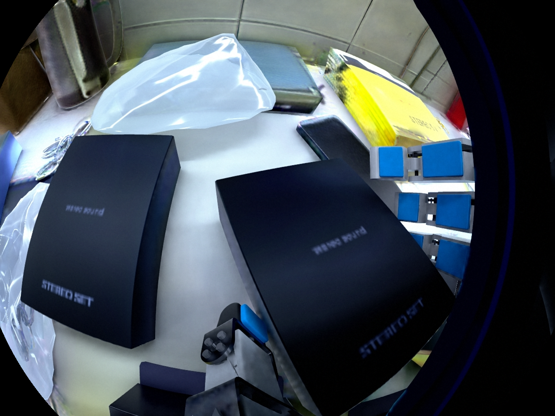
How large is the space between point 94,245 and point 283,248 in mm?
133

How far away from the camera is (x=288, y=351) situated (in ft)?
0.27

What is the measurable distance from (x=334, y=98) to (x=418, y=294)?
35.4 cm

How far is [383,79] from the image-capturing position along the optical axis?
0.991ft

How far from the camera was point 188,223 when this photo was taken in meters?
0.18

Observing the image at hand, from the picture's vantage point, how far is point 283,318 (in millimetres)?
93

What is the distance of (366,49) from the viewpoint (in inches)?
14.47

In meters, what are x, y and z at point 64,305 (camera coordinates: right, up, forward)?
(-0.148, -0.068, 0.078)

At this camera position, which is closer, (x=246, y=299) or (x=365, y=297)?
(x=365, y=297)

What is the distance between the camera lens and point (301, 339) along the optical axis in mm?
86

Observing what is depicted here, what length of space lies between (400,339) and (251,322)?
0.278ft

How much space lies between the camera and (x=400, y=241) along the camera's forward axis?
13.4 cm

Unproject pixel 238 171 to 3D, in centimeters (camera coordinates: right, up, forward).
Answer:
(-4.2, 3.9, 21.9)

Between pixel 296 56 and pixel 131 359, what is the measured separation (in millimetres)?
504

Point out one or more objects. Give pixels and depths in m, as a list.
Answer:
- metal pitcher (83, 82): 0.186 m
- translucent bag (221, 82): 0.189 m

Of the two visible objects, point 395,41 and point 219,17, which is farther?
point 395,41

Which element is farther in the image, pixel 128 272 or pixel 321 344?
pixel 128 272

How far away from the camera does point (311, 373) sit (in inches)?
2.94
